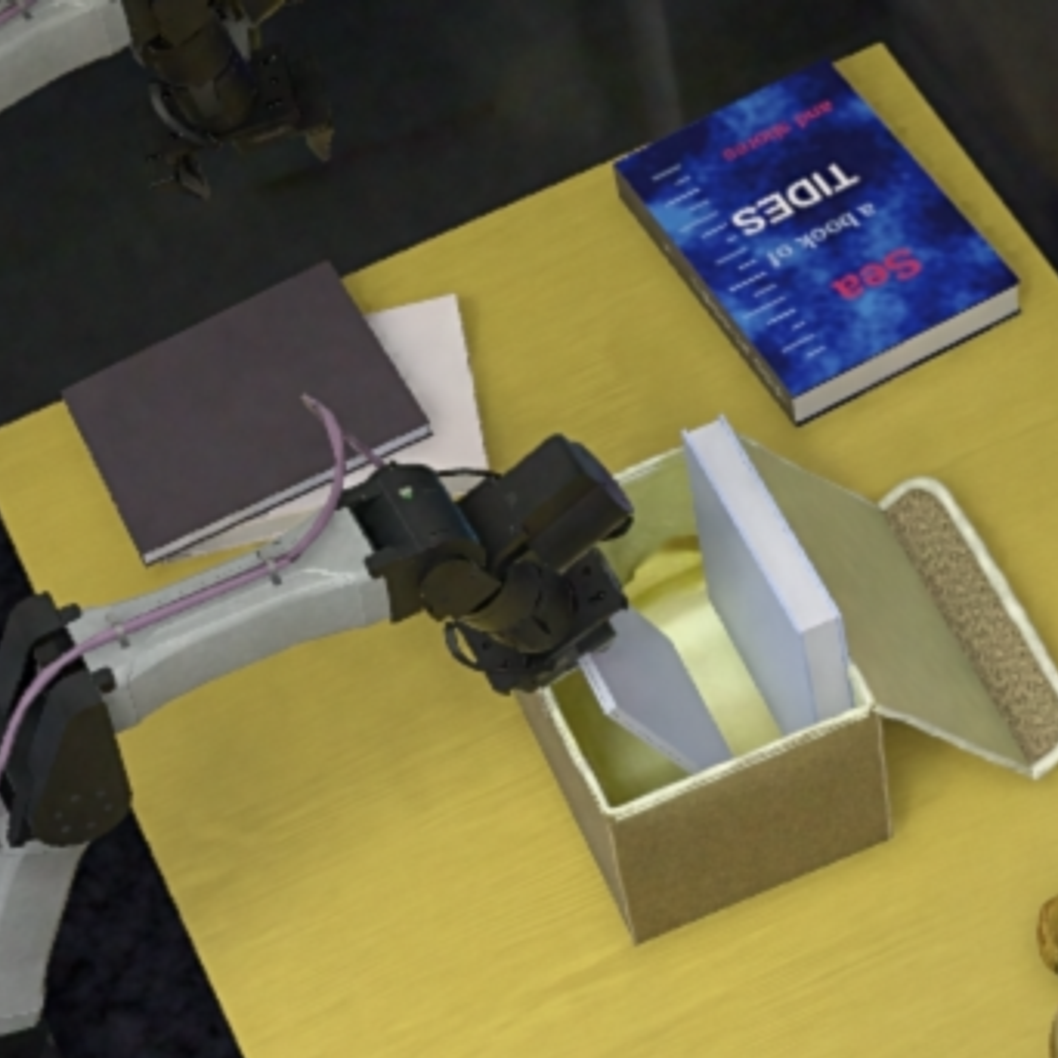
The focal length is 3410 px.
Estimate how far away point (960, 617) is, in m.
2.406
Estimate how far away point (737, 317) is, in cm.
255.2
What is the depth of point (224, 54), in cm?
239.0
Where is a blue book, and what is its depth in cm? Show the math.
Location: (740, 218)
Opposite edges: (713, 318), (918, 161)
Apparent size = √((918 − 713)² + (318 − 161)²) = 258 px
Actual size ≈ 20.3 cm
Depth = focal length × actual size ÷ apparent size = 3410 × 20.3 ÷ 258 = 268.3 cm
